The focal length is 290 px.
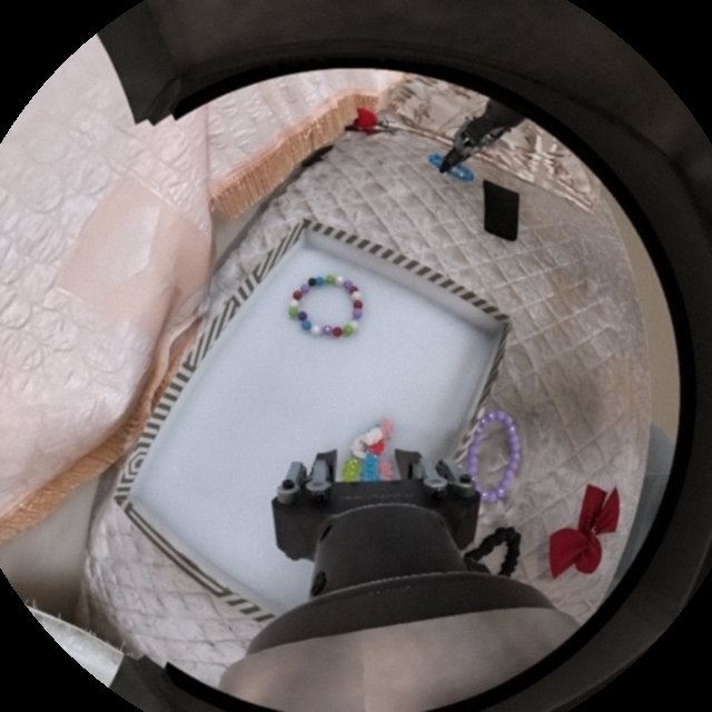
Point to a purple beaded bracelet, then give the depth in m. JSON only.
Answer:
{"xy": [490, 417], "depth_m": 0.234}

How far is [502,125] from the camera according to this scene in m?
0.225

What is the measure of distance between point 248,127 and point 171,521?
1.267ft

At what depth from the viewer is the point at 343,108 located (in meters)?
0.314

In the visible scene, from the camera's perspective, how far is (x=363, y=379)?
24.9cm

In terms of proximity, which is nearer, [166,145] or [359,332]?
[166,145]

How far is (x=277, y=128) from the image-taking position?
0.781ft

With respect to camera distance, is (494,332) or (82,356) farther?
(494,332)

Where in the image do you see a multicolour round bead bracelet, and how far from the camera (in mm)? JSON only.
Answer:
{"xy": [357, 302], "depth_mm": 264}

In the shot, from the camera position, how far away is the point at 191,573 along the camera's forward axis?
0.514 ft

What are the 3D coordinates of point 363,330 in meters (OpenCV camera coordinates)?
(0.007, -0.023, 0.265)

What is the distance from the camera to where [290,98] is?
9.03 inches

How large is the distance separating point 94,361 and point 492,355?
1.137 feet

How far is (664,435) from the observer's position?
0.396 meters

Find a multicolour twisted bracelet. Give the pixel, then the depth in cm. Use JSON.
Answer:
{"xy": [377, 443], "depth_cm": 21.8}

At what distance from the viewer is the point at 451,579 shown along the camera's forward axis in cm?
3.5

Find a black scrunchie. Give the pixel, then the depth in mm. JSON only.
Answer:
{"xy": [512, 536], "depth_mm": 191}

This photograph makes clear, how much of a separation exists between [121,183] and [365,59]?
0.239 metres

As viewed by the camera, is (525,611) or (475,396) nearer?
(525,611)

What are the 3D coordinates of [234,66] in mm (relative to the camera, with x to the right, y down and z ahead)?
(-7, -17, 9)

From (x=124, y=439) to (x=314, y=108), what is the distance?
43.1 centimetres

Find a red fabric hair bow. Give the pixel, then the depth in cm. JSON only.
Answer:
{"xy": [563, 552], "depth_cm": 17.5}
